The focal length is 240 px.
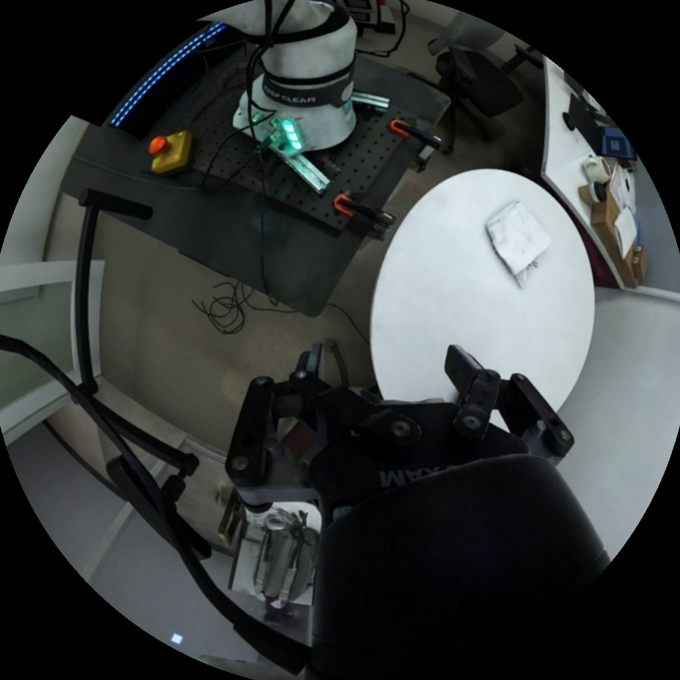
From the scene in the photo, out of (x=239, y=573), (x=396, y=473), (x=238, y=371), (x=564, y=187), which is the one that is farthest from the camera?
(x=238, y=371)

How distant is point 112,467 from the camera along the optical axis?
149 mm

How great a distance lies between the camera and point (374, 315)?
0.53 meters

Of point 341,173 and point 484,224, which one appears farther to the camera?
point 484,224

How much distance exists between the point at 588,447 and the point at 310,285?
1263 mm

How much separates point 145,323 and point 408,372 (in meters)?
1.61

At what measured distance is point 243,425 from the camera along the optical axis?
0.262 ft

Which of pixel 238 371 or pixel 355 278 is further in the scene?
pixel 238 371

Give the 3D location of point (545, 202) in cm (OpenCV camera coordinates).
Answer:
(62.7, -41.8, 46.1)

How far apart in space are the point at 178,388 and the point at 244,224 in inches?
56.52

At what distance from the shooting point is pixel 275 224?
0.38 m

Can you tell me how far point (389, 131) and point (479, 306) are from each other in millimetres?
450

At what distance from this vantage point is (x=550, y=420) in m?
0.07

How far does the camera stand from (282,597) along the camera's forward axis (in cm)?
61.2

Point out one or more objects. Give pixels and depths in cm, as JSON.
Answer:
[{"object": "stop button", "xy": [178, 145], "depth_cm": 27.0}, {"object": "desk chair", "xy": [483, 107], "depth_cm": 57.0}, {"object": "white cloth", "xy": [528, 240], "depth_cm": 46.7}]

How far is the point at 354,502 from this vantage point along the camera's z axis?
0.06 m

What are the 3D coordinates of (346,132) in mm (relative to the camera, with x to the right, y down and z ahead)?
(10, -342, 296)

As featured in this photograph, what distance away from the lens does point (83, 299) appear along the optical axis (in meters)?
0.24
